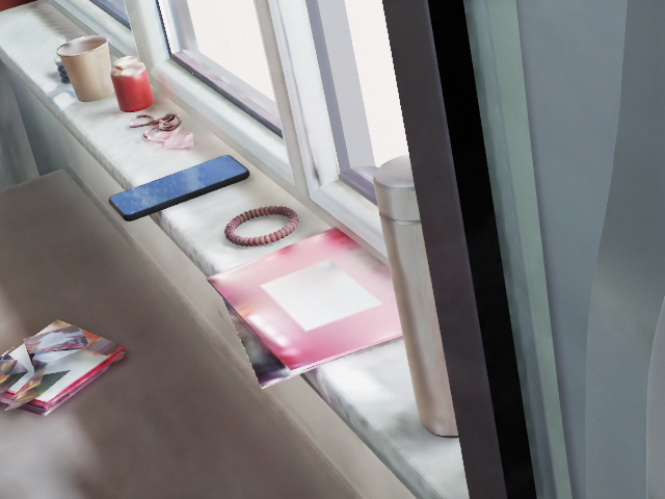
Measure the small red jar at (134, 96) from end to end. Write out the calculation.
Physical size: about 5.0 cm
Edge pixels: (129, 76), (138, 111)
Size in the image = sqrt((138 - 129)^2 + (111 - 76)^2) = 36 px
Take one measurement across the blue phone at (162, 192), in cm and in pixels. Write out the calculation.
Physical size: about 16.3 cm
Edge pixels: (115, 210), (242, 164)
Size in the image = sqrt((242 - 115)^2 + (210 - 164)^2) = 135 px
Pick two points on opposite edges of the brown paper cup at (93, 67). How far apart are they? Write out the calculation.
Physical size: about 6.5 cm
Edge pixels: (65, 71), (111, 66)
Size in the image = sqrt((111 - 65)^2 + (71 - 66)^2) = 46 px
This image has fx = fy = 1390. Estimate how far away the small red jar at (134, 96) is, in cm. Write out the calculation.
Depth = focal length * physical size / size in the image = 1390 * 5.0 / 36 = 193.1 cm
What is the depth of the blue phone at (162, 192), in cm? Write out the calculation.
Depth = focal length * physical size / size in the image = 1390 * 16.3 / 135 = 167.8 cm
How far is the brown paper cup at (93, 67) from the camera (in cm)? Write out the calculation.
Depth = focal length * physical size / size in the image = 1390 * 6.5 / 46 = 196.4 cm
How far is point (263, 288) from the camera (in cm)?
139.4
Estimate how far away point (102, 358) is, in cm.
167.4
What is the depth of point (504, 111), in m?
0.79
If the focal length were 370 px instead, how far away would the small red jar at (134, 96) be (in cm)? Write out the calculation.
Depth = focal length * physical size / size in the image = 370 * 5.0 / 36 = 51.4 cm
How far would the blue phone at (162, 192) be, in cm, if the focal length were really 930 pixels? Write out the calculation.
Depth = focal length * physical size / size in the image = 930 * 16.3 / 135 = 112.3 cm
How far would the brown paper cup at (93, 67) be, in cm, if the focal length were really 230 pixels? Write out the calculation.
Depth = focal length * physical size / size in the image = 230 * 6.5 / 46 = 32.5 cm
